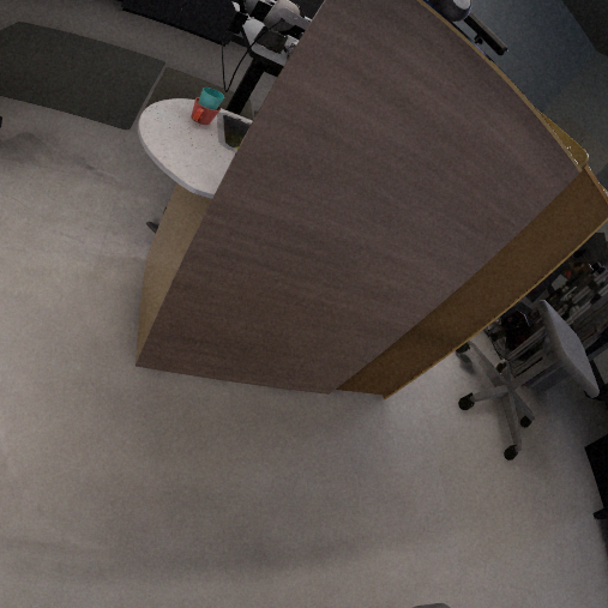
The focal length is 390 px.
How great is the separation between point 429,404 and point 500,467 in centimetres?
51.7

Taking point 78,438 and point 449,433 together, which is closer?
point 78,438

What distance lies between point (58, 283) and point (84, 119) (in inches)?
39.03

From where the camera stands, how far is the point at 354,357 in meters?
1.096

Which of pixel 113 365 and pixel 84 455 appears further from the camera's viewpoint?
pixel 113 365

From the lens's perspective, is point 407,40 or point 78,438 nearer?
point 407,40

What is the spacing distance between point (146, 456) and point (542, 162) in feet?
3.478

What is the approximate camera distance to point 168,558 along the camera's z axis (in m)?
0.691

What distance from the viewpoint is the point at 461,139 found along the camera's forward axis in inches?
23.11

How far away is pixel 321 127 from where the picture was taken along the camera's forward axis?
1.769 ft

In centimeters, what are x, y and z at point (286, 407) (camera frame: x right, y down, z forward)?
(-5.1, 30.5, 113.5)

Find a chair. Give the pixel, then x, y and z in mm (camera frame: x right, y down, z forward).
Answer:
[572, 351], at (1276, 215, 1556)

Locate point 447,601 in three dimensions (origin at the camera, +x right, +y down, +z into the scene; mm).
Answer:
(492, 960, 969)

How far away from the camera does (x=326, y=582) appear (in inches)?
33.07

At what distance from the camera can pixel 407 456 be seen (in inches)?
50.44

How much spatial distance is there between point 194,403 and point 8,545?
0.588 metres

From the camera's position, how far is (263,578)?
0.769m

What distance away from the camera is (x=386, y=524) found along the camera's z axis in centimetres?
105.4
